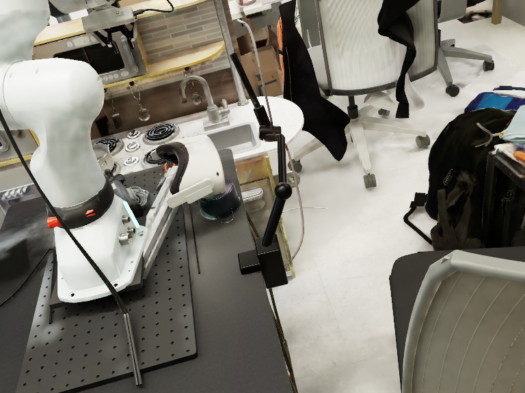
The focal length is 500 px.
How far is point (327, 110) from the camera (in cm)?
201.9
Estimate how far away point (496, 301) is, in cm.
53.6
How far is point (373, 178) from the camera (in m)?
2.160
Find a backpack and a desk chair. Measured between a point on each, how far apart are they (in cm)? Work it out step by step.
Backpack: at (464, 211), depth ~ 167.7 cm
Desk chair: at (368, 44), depth ~ 199.9 cm
Gap in the image plane ~ 70.8 cm
Depth gap = 199.9 - 167.7 = 32.2 cm
Distance = sqrt(gap in the image plane**2 + depth gap**2) = sqrt(70.8**2 + 32.2**2) = 77.8 cm
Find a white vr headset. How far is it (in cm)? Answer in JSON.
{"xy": [196, 166], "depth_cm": 99.4}
